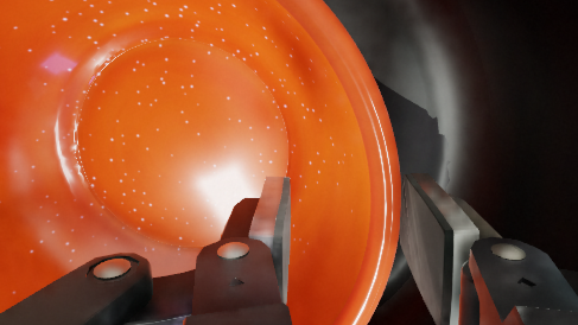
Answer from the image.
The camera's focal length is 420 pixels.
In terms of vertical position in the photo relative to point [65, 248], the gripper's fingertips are further up.
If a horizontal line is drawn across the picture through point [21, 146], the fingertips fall below it.
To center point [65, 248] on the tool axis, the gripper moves 10.8 cm to the left and 3.9 cm down.
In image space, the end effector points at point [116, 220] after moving down.
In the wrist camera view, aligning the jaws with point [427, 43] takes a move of 3.6 cm to the right and 4.3 cm up.
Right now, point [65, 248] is 12.5 cm from the gripper tips.
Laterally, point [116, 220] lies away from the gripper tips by 9.2 cm to the left.
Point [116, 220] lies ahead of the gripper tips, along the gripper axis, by 6.0 cm.
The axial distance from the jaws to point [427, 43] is 5.5 cm.
